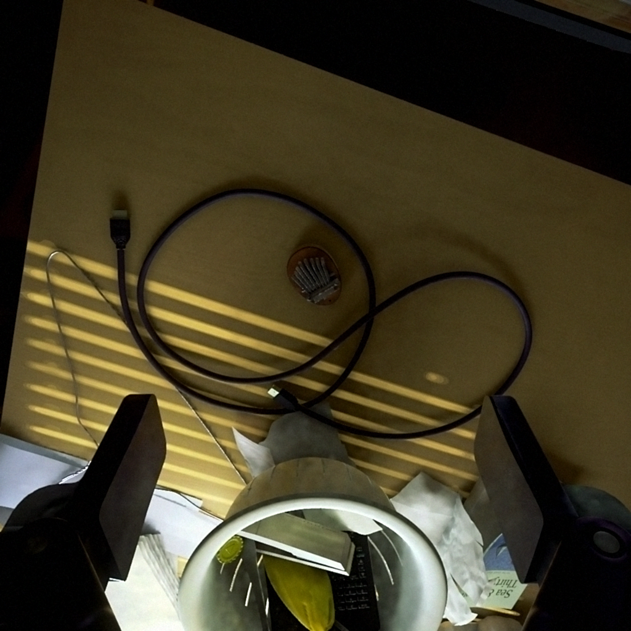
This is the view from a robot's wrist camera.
The coiled cable @ [119, 231] and pixel [214, 7]: which one is nearer to the camera? Answer: the coiled cable @ [119, 231]
Camera-wise, pixel [485, 413] or pixel [424, 76], which is closer? Answer: pixel [485, 413]
Using depth, how far is pixel [424, 76] from pixel [559, 82]? A rough figure will do. Spell it out. Answer: fourteen inches
the depth at pixel [345, 619]? A rough figure will do. Spell it out. Answer: twenty-two inches
Quick one: depth of pixel [189, 541]? A rough figure will do. Spell it out. Answer: twenty-six inches
How far from the camera would you say pixel [559, 82] is? A rough figure will do. Spell it out. Answer: forty-six inches
Along the viewing direction, how far away is pixel [225, 25]? A rough figure will do. Spell it out. Answer: forty-four inches
